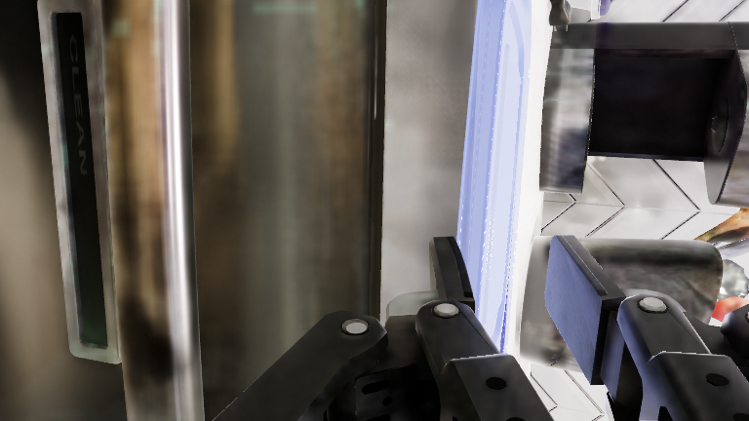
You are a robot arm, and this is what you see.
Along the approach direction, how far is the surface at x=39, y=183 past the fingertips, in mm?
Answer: approximately 120 millimetres
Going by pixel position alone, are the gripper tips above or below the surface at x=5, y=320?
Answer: above
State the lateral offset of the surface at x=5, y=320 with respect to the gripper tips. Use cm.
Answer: 22.1 centimetres left
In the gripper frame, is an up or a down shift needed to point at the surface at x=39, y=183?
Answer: down
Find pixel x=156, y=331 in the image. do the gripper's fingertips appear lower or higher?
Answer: higher
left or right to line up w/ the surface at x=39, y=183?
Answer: left
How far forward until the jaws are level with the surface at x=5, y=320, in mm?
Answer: approximately 118 millimetres
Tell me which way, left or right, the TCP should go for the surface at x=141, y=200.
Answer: left
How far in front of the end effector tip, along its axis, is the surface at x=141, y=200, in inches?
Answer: approximately 1.6 inches
